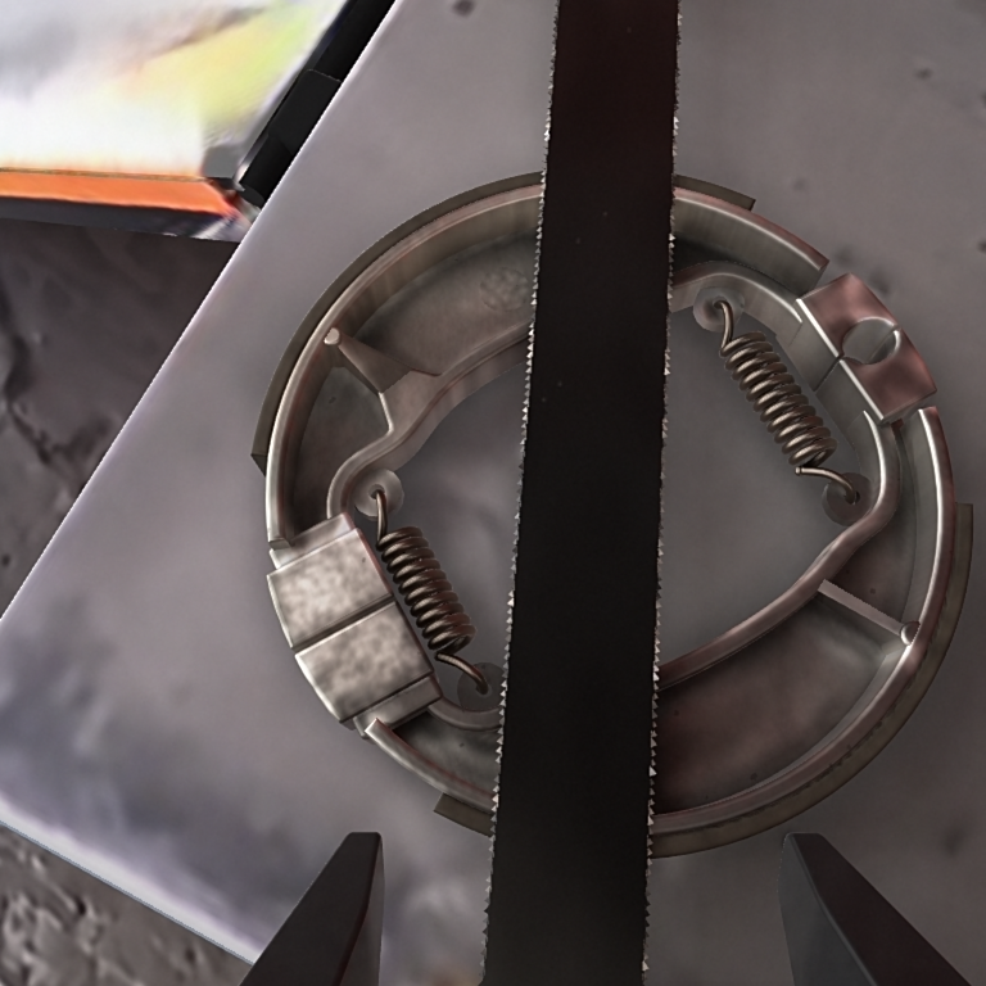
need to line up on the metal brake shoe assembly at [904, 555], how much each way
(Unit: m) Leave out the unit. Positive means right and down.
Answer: +0.057, -0.012
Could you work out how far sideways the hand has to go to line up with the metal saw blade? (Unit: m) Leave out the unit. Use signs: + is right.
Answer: +0.005
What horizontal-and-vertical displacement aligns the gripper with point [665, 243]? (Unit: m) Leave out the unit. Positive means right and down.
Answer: +0.019, -0.057
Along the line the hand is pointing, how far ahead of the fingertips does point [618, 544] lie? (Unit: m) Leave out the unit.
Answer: 0.048
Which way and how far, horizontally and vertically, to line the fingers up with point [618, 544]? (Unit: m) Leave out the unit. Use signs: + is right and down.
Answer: +0.009, -0.018
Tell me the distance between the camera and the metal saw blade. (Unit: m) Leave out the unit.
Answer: 0.170
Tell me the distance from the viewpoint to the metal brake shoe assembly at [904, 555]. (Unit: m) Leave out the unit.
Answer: 0.180
